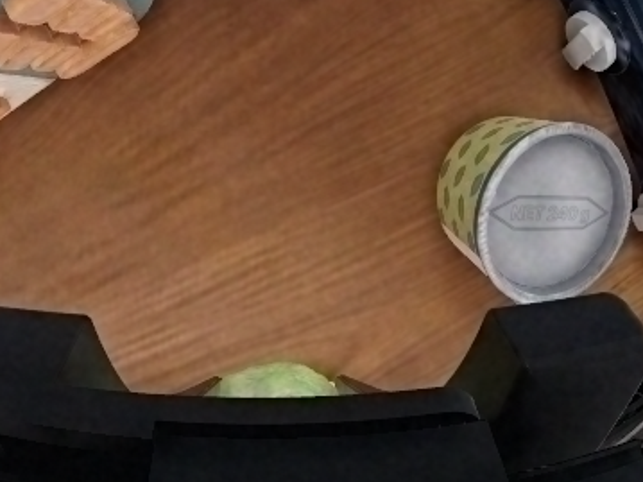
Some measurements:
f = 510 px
**Question:** 30 cm — is the point at (556, 49) closer than that to the camera?
**Answer:** yep

**Question:** Relative to the camera, is the point at (135, 404) nearer than the point at (45, 303)?
**Answer:** yep

**Question:** Along the viewing direction, how far away is the point at (350, 271)? Use cm.
**Answer:** around 22.7 cm

**Question:** What distance is there between the point at (556, 49) and the point at (251, 334)? Use cm.
**Answer:** around 19.3 cm

**Question:** Find the depth of the point at (427, 357). Use cm.
**Answer:** around 24.3 cm

**Question:** The point at (58, 275) — depth? Use cm.
**Answer:** around 21.9 cm

